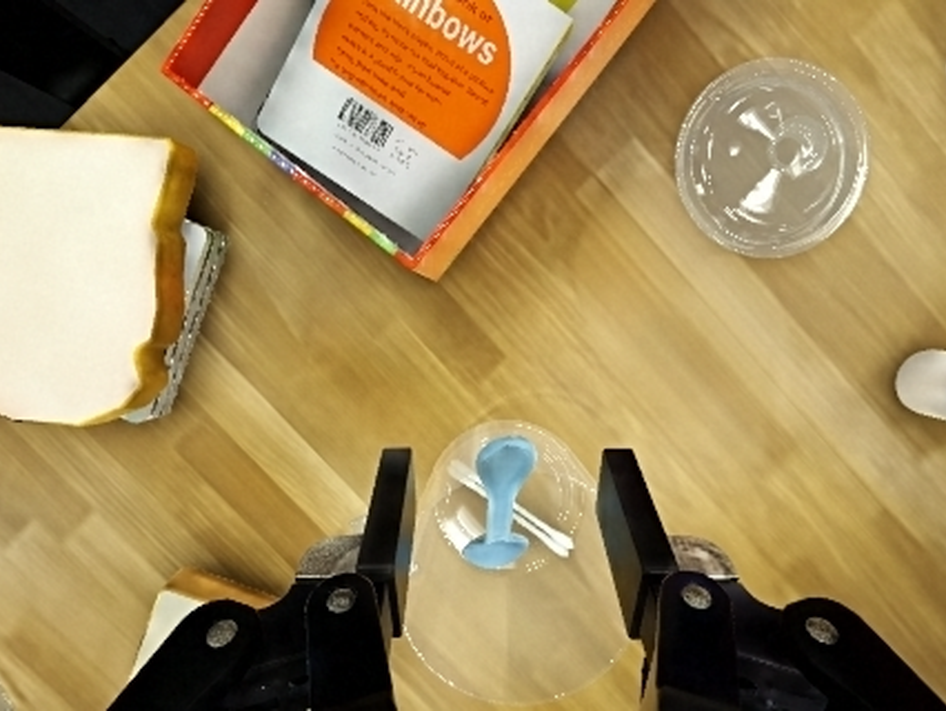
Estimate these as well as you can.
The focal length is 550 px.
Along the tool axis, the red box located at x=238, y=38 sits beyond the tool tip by 120 millimeters.
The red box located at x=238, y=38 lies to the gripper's left.
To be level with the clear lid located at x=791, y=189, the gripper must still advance 152 millimeters.
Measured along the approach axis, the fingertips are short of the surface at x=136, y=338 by 106 millimeters.
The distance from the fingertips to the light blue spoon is 54 millimeters.
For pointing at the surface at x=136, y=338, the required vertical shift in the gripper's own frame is down.
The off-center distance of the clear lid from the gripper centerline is 138 millimeters right.
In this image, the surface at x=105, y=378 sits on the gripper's left.
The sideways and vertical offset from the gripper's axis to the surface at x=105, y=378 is 174 millimeters left and 34 millimeters down.
